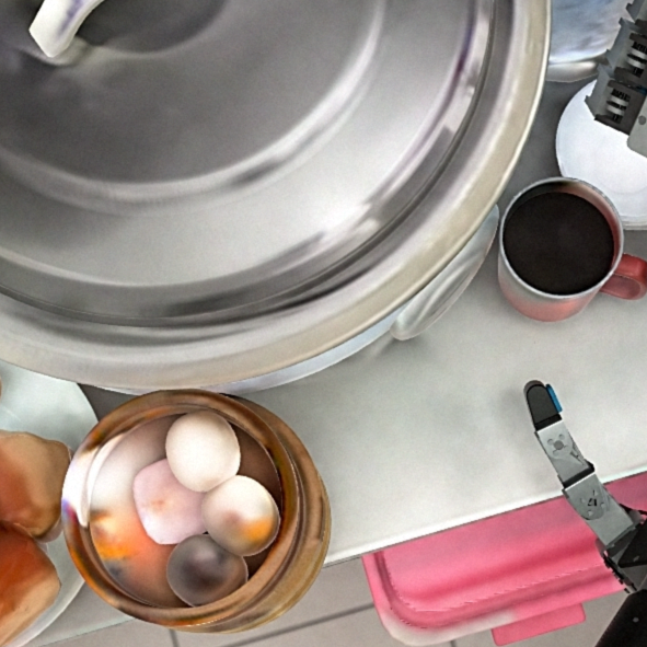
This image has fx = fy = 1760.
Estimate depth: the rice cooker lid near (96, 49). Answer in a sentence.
The photo places the rice cooker lid near (96, 49) at a depth of 100 centimetres.
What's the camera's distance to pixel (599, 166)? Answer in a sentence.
From the lens, pixel (599, 166) is about 126 centimetres away.
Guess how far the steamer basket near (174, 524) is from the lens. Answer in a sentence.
In camera coordinates, the steamer basket near (174, 524) has a depth of 109 centimetres.
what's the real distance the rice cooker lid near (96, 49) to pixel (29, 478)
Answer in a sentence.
Going straight from the rice cooker lid near (96, 49) to pixel (29, 478) covers 32 centimetres.
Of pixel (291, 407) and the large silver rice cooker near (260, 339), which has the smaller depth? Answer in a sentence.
From the camera's viewpoint, the closer of pixel (291, 407) and the large silver rice cooker near (260, 339) is the large silver rice cooker near (260, 339).
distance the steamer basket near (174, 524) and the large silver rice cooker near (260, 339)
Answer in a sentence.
The real-world distance between the steamer basket near (174, 524) and the large silver rice cooker near (260, 339) is approximately 15 centimetres.
